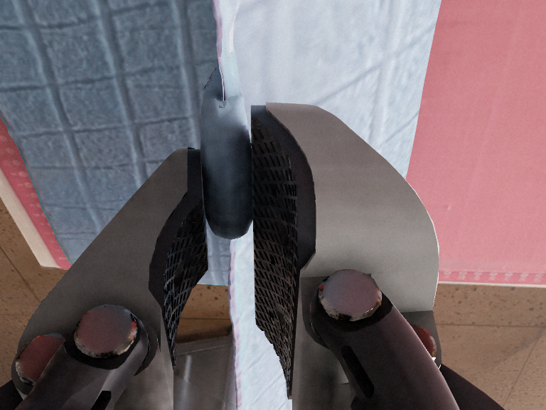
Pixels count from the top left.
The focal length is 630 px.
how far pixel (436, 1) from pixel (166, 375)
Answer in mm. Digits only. 118
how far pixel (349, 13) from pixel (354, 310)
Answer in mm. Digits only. 79
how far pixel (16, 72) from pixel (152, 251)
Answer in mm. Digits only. 243
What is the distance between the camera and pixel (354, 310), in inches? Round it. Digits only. 3
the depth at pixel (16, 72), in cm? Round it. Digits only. 31
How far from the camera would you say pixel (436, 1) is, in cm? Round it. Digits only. 16
